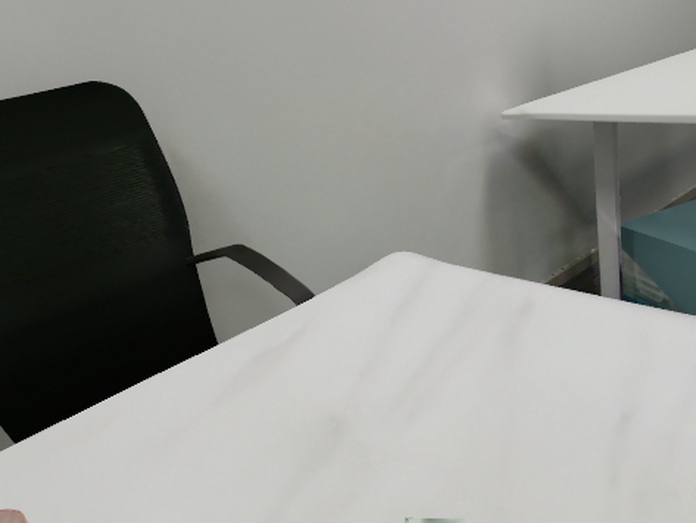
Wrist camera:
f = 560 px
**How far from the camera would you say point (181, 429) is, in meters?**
0.481 m.

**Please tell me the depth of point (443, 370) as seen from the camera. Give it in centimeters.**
It's about 46.0 cm away.

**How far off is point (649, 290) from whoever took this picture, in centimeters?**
The depth is 167.8 cm.

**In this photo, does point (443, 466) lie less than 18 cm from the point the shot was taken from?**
no

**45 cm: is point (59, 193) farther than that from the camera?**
yes

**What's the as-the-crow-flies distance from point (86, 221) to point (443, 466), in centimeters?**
Close to 90.2 cm.

